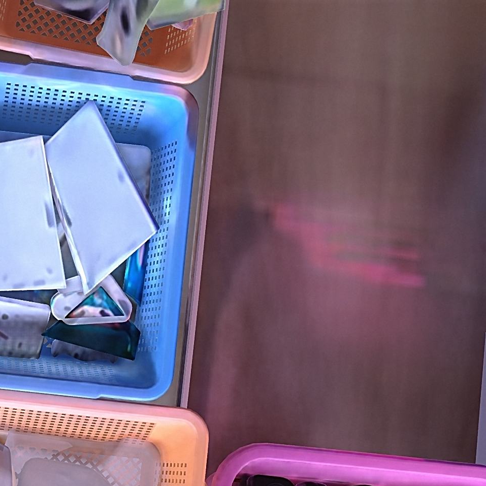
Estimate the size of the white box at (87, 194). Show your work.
Physical size ≈ 17.0 cm
Opposite edges: (55, 133), (122, 261)
Size in the image = √((122 - 55)² + (261 - 133)²) = 144 px
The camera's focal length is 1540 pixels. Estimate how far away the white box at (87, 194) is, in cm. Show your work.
Depth = focal length · physical size / size in the image = 1540 · 17.0 / 144 = 181.8 cm
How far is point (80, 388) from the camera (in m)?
1.745
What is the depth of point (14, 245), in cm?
178.5
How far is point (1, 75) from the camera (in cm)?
176.6
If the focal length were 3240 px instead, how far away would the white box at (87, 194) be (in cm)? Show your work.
Depth = focal length · physical size / size in the image = 3240 · 17.0 / 144 = 382.5 cm
